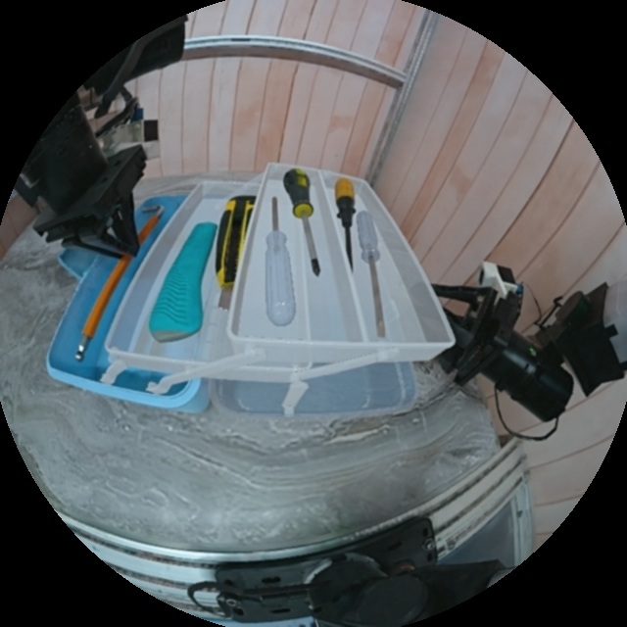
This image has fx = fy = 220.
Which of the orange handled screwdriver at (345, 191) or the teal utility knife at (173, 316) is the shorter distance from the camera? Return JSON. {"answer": "teal utility knife"}
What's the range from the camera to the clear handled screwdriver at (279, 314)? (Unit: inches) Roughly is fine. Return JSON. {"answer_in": 4}
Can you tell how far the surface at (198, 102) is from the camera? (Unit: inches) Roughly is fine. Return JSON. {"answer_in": 13}
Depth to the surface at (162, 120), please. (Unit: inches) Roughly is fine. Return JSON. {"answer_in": 13}
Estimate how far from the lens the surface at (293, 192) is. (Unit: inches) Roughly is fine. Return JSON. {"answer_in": 7}
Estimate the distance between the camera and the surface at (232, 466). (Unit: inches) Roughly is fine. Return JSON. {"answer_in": 6}
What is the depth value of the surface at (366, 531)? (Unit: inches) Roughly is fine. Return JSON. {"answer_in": 5}
